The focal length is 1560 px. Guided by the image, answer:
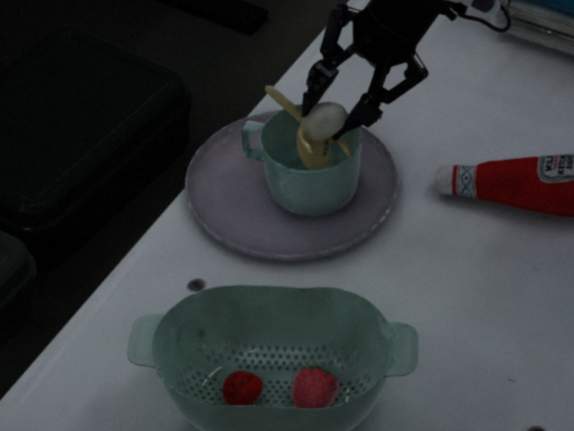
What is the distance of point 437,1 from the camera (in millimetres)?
1784

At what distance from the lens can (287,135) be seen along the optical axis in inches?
78.37

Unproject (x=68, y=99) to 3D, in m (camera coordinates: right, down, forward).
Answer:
(-0.392, -0.209, 2.791)

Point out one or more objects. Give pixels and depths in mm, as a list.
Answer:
- red ketchup bottle (562,179): 1898 mm
- green colander (350,314): 1744 mm
- red strawberry (250,391): 1711 mm

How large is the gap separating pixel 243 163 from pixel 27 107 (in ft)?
2.847

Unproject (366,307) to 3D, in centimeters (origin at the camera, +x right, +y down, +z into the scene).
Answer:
(8.8, 10.1, 172.0)

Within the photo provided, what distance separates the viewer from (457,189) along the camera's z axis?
1.951m

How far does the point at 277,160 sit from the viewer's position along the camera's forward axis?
78.57 inches

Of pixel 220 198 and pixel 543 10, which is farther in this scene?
pixel 543 10

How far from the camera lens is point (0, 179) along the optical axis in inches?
104.23

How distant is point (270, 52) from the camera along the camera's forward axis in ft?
10.197

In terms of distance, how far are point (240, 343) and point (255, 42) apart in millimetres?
1434

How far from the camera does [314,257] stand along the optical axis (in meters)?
1.894

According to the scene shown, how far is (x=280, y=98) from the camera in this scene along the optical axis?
74.70 inches

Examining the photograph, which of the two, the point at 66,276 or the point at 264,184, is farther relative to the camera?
the point at 66,276

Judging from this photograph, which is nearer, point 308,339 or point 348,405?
point 348,405

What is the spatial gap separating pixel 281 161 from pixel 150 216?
0.825m

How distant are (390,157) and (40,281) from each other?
0.901m
